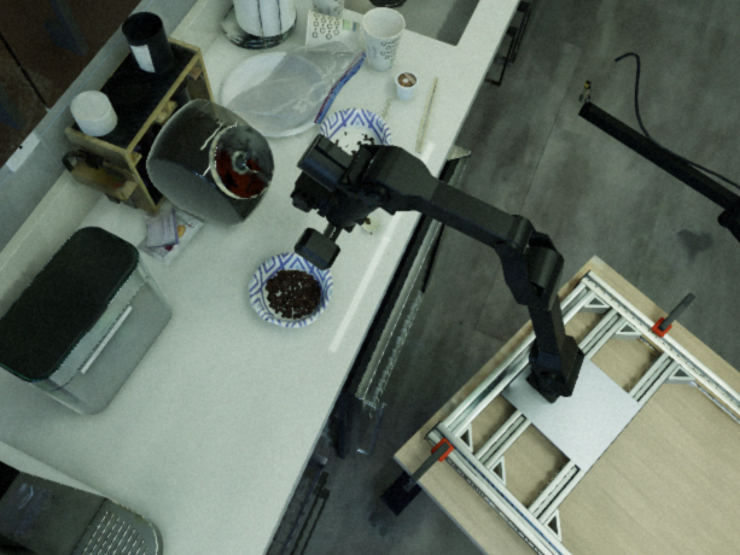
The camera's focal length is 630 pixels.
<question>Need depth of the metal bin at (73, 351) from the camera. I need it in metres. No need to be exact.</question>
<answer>0.9m</answer>
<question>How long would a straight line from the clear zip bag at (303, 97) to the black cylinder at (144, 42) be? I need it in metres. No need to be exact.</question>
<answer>0.3m</answer>
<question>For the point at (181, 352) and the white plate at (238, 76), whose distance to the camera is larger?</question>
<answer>the white plate at (238, 76)</answer>
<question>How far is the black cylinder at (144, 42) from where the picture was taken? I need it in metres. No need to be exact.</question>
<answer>1.1m</answer>
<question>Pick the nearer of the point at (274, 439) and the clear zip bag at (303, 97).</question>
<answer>the point at (274, 439)</answer>
